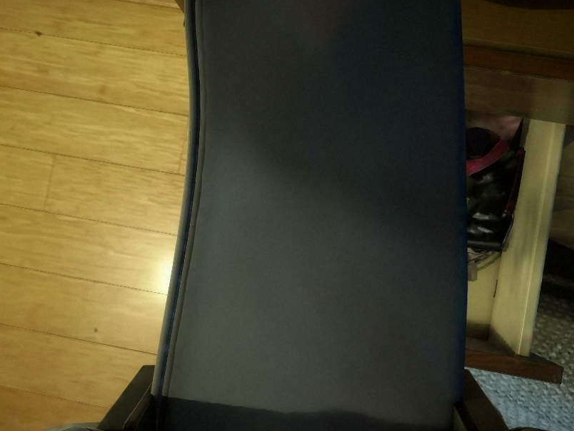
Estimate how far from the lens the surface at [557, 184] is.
1577 mm
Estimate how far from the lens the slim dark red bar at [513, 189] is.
772 mm
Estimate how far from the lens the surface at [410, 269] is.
133 mm
